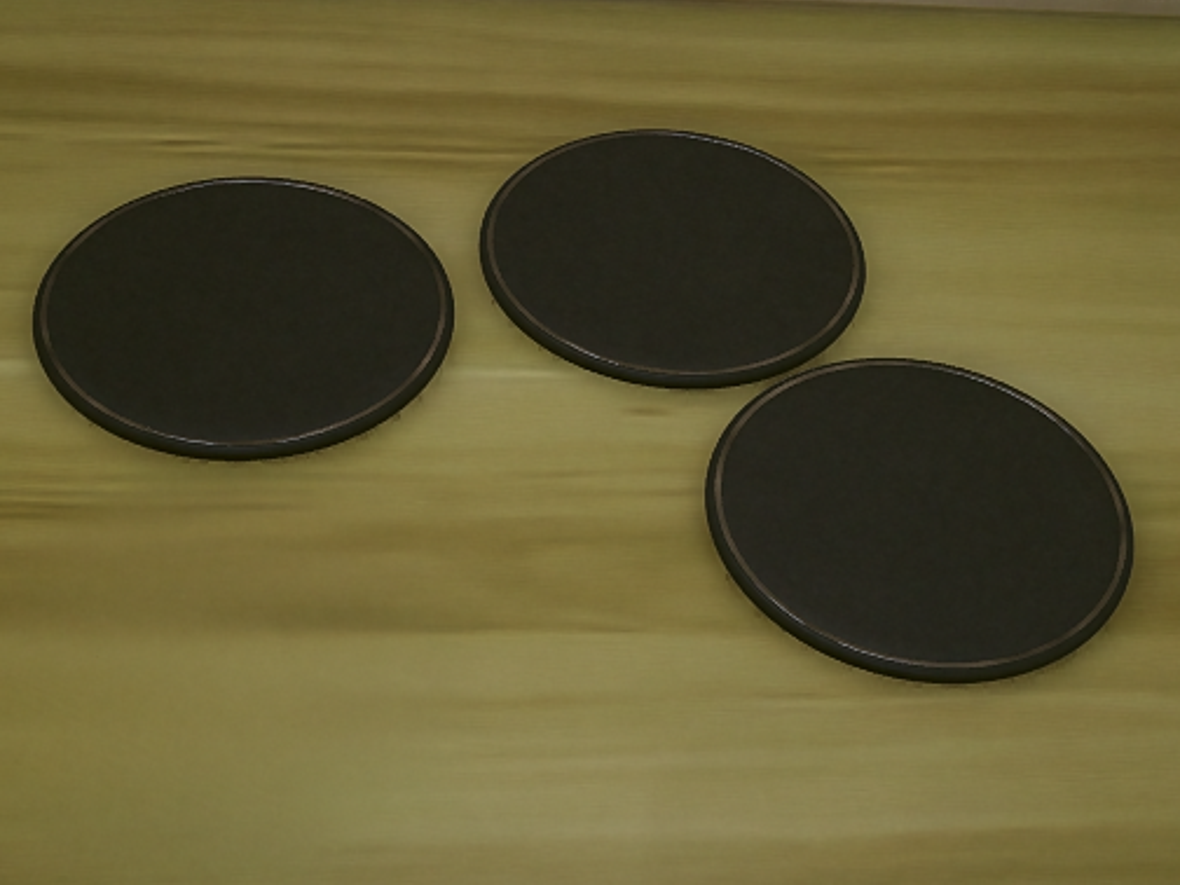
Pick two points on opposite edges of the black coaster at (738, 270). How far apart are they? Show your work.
Physical size ≈ 11.0 cm
Edge pixels: (480, 240), (865, 278)
Apparent size = √((865 - 480)² + (278 - 240)²) = 387 px
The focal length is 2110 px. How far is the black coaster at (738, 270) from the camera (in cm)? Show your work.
Depth = focal length × physical size / apparent size = 2110 × 11.0 / 387 = 60.0 cm
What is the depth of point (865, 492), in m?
0.542
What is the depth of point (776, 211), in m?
0.620
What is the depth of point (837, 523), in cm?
53.4
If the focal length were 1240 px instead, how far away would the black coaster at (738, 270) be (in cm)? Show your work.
Depth = focal length × physical size / apparent size = 1240 × 11.0 / 387 = 35.2 cm
